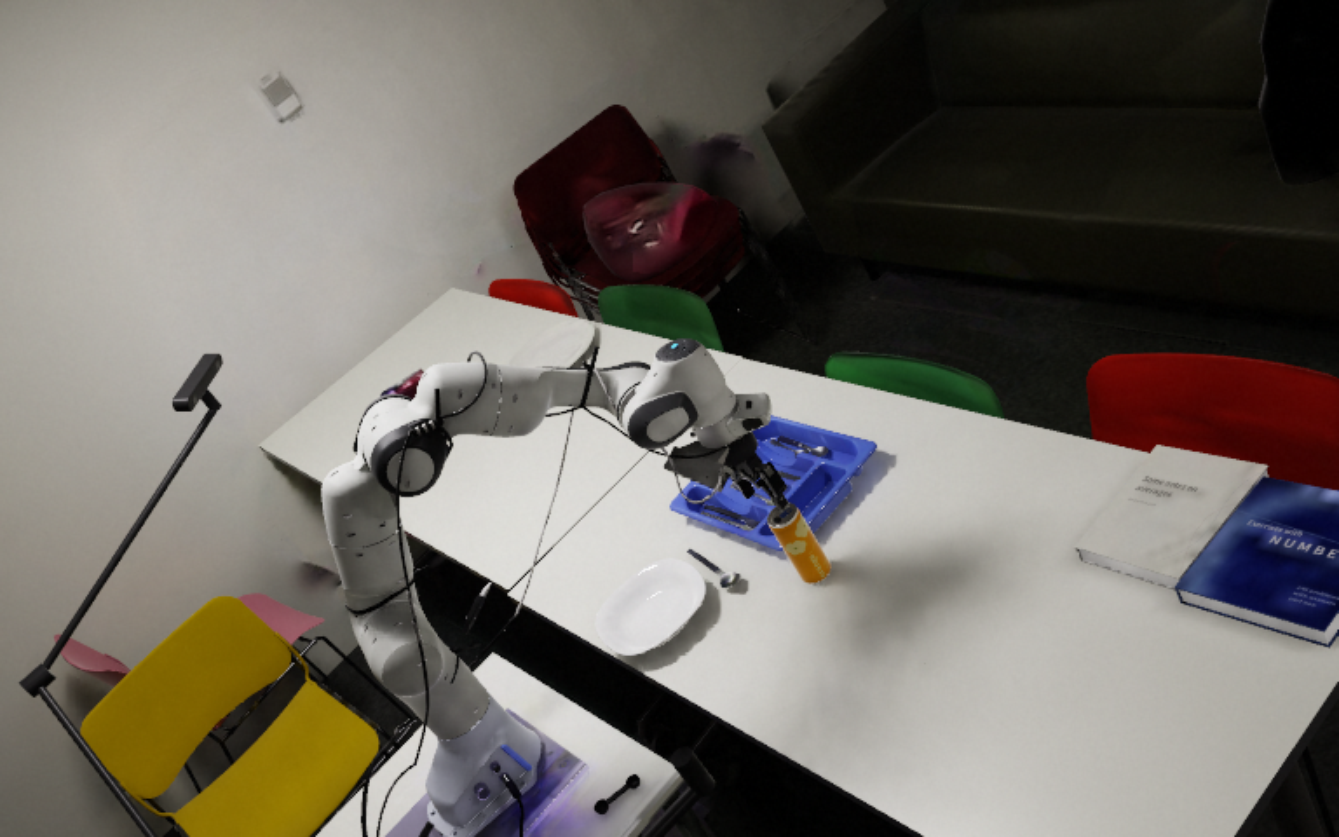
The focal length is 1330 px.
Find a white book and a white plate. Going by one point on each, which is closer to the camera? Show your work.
White book: at (1186, 501), depth: about 200.2 cm
White plate: at (672, 586), depth: about 247.0 cm
Comparison: 200.2 < 247.0
Closer: white book
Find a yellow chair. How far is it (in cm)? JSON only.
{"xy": [185, 686], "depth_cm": 324.7}
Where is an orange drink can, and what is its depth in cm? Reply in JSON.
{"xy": [783, 527], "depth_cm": 223.2}
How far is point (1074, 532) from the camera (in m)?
2.11
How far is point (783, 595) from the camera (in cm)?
232.3
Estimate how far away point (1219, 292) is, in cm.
321.3
